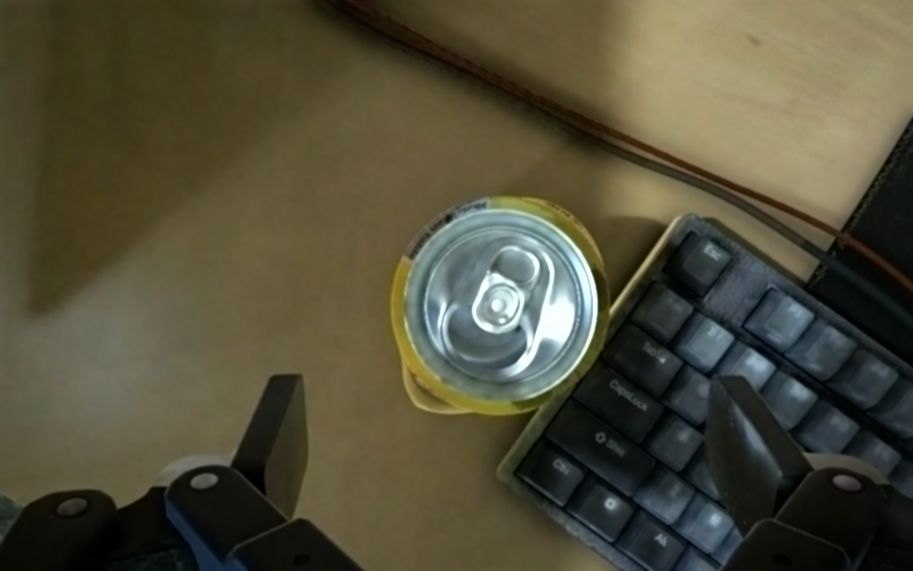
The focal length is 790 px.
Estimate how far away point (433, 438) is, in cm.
33.7
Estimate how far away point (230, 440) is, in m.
0.338
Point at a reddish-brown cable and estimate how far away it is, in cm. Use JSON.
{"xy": [390, 21], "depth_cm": 33.4}
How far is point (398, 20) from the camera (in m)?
0.345
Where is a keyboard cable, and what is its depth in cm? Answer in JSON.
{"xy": [857, 278], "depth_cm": 33.0}
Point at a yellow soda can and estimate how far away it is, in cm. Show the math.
Position in the image: (520, 269)
Opposite edges: (391, 305), (609, 305)
Size in the image = 609 - 391 = 218 px
Actual size ≈ 6.3 cm
Depth = focal length × actual size / size in the image = 790 × 6.3 / 218 = 22.8 cm
